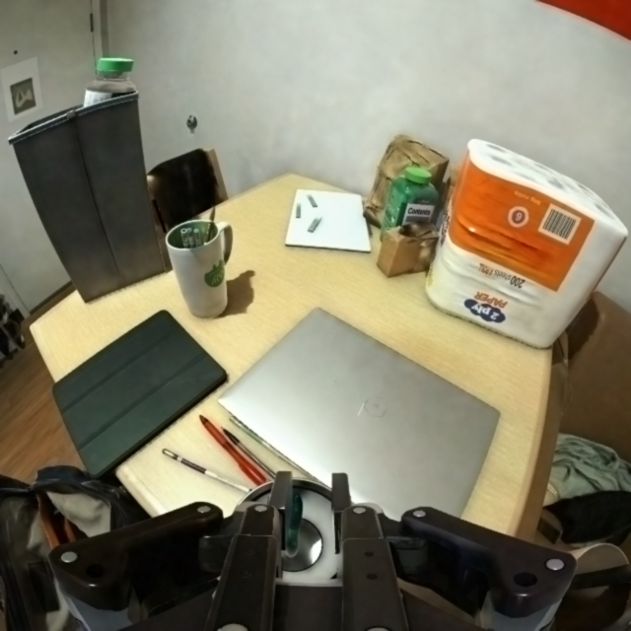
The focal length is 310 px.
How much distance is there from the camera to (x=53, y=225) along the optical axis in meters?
0.377

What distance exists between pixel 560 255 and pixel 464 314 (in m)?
0.212

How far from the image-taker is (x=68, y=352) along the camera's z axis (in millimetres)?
433

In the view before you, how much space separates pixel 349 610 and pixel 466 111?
82.6 cm

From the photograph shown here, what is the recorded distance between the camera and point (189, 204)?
860mm

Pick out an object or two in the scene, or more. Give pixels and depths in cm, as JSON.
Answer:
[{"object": "red pen", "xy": [252, 476], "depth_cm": 33.4}, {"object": "dark green tablet case", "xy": [157, 389], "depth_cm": 39.8}, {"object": "small brown box", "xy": [394, 251], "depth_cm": 57.3}, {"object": "paper towel pack", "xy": [511, 261], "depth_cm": 43.3}, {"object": "white rectangular slab", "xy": [343, 212], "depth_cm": 78.5}, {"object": "grey bin", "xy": [84, 219], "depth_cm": 40.9}]

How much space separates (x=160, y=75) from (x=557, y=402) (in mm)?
1838

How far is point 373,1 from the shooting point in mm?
483

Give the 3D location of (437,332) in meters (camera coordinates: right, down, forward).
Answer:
(0.217, 0.031, 0.529)

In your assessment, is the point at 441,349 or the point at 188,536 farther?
the point at 441,349

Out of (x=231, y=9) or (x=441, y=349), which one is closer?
(x=441, y=349)

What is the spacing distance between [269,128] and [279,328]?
76.9 centimetres

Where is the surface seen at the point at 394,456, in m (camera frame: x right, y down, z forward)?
(0.098, 0.176, 0.353)

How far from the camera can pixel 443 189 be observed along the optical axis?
72.9cm

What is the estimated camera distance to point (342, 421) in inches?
15.12

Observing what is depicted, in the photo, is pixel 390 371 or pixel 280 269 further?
pixel 280 269

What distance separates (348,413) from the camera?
392 mm

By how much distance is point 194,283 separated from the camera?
44.4 cm
